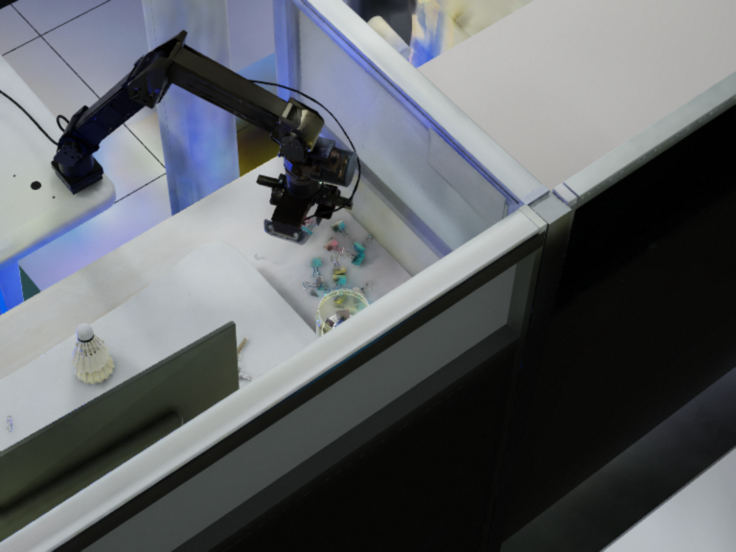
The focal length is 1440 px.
Of the point at (677,149) and the point at (209,5), the lower depth value goes to the point at (677,149).
Relative to the camera, the badminton shuttlecock at (78,359) sits at a depth of 2.2 m.
The point at (323,532) sits 2.2 m from the camera.
Comparing how far the point at (112,109) and the point at (499,52) are from the camera, the farther is the point at (499,52).
Measured from the camera, the point at (510,329) is 2.2 m away.
The camera depth at the point at (336,533) is 2.3 m.
The estimated distance from the badminton shuttlecock at (78,359) to the point at (209,5) is 0.7 m.
